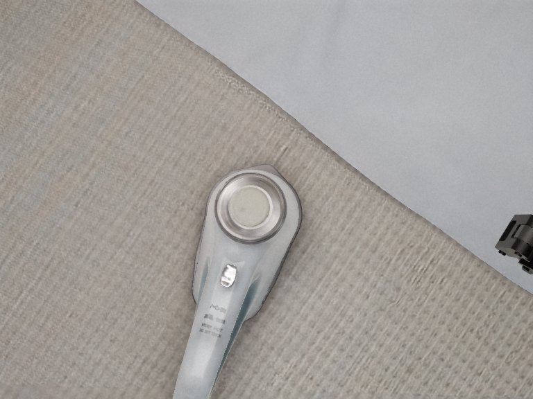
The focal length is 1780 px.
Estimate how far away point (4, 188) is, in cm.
147.7
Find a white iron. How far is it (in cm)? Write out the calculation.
Position in the image: (247, 253)
Opposite edges: (219, 373), (264, 164)
Size in pixels = sqrt((264 - 219)**2 + (373 - 164)**2) = 214 px
Physical size ~ 17.6 cm
Depth = focal length * physical size / size in pixels = 1780 * 17.6 / 214 = 146.4 cm
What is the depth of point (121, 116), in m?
1.48
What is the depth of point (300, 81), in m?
1.48
